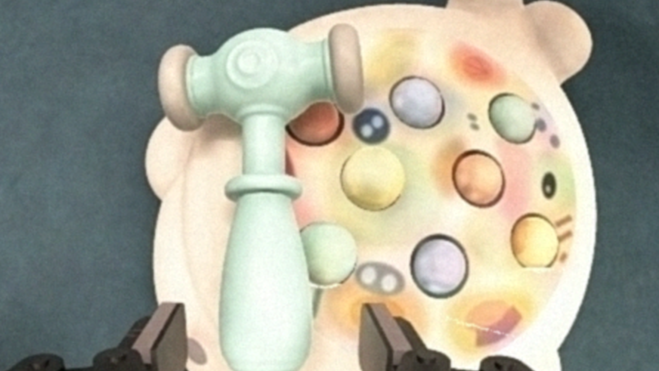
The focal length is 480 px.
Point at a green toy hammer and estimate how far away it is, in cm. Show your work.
Location: (268, 70)
Edges: (251, 29), (313, 316)
Span in pixels = sqrt((313 - 251)^2 + (316 - 29)^2) = 294 px
True span: about 9.8 cm
Depth = focal length * true span / span in pixels = 480 * 9.8 / 294 = 16.0 cm
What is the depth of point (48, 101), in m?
0.245
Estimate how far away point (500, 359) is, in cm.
9.9
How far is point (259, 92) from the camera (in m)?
0.154
